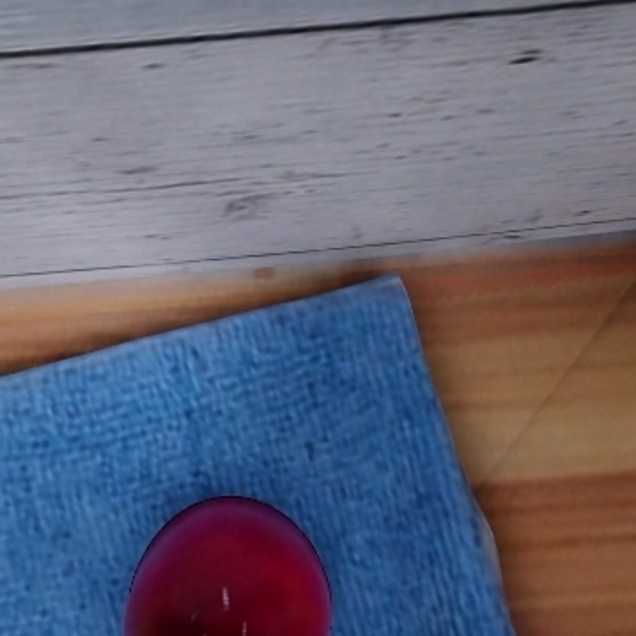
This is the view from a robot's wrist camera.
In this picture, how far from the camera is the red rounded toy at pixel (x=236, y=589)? 16 cm.
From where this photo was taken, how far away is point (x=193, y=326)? 21 cm.
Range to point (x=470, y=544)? 21 cm.
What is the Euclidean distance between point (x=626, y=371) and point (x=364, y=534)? 7 cm.
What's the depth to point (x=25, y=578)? 20 cm.
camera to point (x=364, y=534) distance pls 21 cm.
